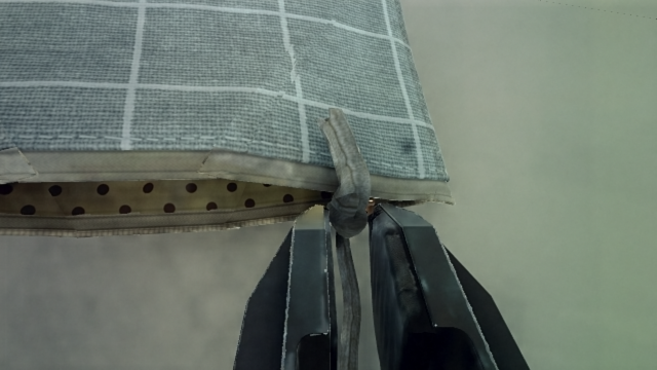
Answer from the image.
Estimate the distance between the camera and pixel (555, 17). Answer: 0.211 metres
How far away from the viewer does pixel (401, 54) sit? Answer: 0.133 metres
Depth check: which is nearer the camera, pixel (337, 97) or pixel (128, 156)? Answer: pixel (128, 156)
